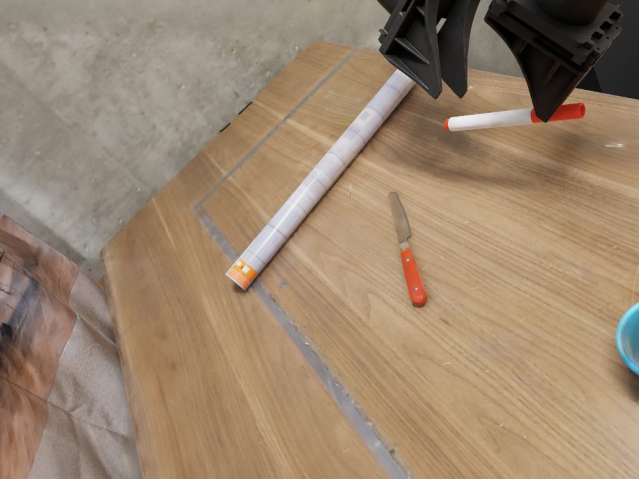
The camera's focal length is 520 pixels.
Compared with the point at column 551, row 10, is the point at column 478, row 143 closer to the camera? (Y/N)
N
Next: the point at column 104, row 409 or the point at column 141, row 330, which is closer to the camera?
point at column 104, row 409
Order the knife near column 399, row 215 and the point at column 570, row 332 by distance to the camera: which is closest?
point at column 570, row 332
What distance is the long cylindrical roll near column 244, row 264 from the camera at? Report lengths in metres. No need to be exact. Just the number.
0.79
